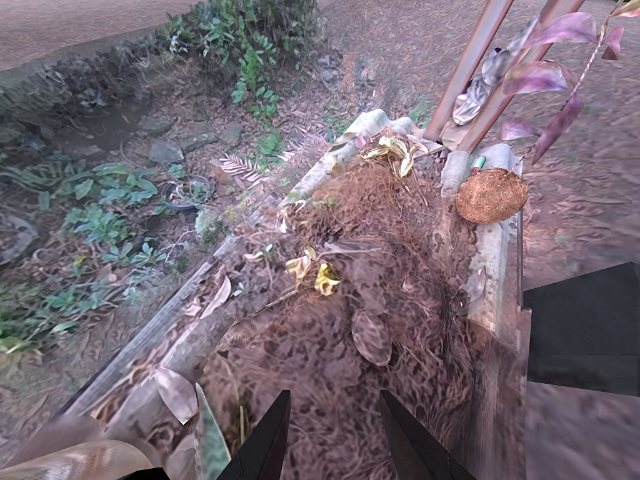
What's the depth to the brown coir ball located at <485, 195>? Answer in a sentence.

The range from the camera to the brown coir ball located at <485, 195> is 267 mm.

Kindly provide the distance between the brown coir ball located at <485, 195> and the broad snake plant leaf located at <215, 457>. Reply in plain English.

Straight-line distance, the brown coir ball located at <485, 195> to the broad snake plant leaf located at <215, 457>: 418 mm.

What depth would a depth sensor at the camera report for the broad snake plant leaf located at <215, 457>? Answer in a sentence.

The picture puts the broad snake plant leaf located at <215, 457> at a depth of 158 mm.

